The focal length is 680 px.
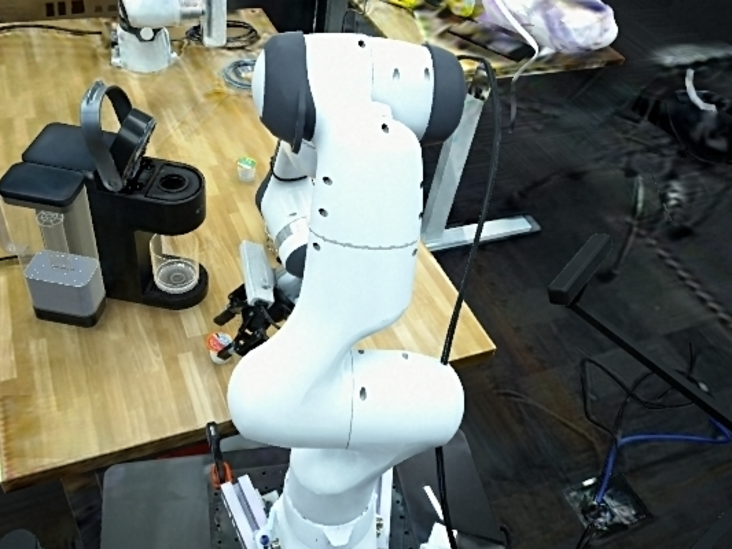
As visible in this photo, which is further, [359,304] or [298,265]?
[298,265]

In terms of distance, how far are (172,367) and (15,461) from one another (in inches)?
11.48

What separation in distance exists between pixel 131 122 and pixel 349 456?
651mm

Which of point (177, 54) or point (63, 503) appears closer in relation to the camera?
point (63, 503)

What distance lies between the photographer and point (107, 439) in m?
1.11

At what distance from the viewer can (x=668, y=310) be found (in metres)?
2.62

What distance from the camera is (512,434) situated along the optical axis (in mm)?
2124

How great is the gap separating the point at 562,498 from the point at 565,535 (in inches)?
4.40

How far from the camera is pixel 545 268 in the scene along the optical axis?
2.70 m

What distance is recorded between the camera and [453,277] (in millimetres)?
2584

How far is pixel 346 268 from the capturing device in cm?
63.6

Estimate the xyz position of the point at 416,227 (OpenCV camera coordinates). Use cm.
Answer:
(4.8, -4.5, 65.1)

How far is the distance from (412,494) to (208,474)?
330 mm

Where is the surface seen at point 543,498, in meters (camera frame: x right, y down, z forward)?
(0.507, 0.644, 1.982)

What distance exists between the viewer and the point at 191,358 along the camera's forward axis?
4.099 feet

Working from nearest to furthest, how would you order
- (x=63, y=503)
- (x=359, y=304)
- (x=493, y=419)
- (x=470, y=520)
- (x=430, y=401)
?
(x=359, y=304) < (x=430, y=401) < (x=470, y=520) < (x=63, y=503) < (x=493, y=419)

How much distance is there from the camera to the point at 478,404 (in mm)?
2186

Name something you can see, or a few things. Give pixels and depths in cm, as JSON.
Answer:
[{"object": "clear cup", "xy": [169, 273], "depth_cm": 127.0}, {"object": "black coffee maker", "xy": [131, 194], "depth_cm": 114.2}, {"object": "water tank lid", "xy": [46, 191], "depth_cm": 105.9}]
